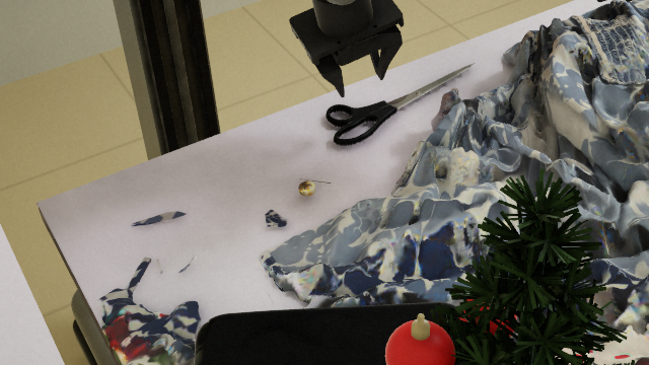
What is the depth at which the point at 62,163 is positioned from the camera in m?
2.38

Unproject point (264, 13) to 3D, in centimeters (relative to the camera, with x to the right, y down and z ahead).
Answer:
(-17.9, -50.0, 286.4)

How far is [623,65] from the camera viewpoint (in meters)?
1.06

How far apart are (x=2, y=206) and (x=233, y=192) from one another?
139.3cm

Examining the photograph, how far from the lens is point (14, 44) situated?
102.45 inches

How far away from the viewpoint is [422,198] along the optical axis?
3.138 feet

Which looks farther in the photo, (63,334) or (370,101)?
(63,334)

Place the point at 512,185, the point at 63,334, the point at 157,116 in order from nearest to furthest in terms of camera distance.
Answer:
the point at 512,185, the point at 157,116, the point at 63,334

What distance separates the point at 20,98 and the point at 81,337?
1014 mm

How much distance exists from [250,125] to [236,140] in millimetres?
31

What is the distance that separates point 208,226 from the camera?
39.48 inches

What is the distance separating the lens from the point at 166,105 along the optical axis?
4.689 ft

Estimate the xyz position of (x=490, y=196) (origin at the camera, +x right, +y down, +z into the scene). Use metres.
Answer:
(0.163, 0.014, 0.953)

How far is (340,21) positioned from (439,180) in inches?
7.85

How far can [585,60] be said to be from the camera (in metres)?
1.06

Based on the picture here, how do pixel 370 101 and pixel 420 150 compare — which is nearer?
pixel 420 150

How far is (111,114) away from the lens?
2524mm
